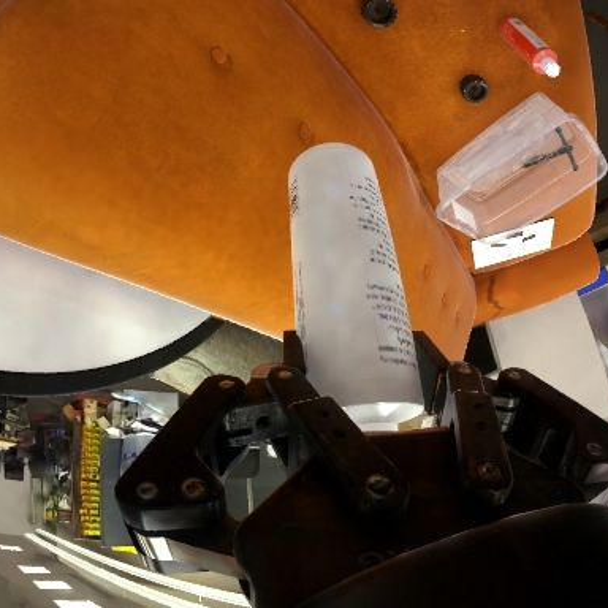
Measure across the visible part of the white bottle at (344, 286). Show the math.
Real span ~ 4.6 cm
Opposite edges: (294, 296), (400, 275)
Span in pixels = sqrt((400 - 294)**2 + (296 - 275)**2) = 108 px
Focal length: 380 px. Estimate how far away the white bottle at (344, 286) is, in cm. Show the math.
Depth = focal length * real span / span in pixels = 380 * 4.6 / 108 = 16.2 cm
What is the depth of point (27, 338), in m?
0.364
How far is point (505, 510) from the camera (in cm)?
6.6
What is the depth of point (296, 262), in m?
0.170
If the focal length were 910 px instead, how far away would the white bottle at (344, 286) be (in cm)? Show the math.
Depth = focal length * real span / span in pixels = 910 * 4.6 / 108 = 38.8 cm
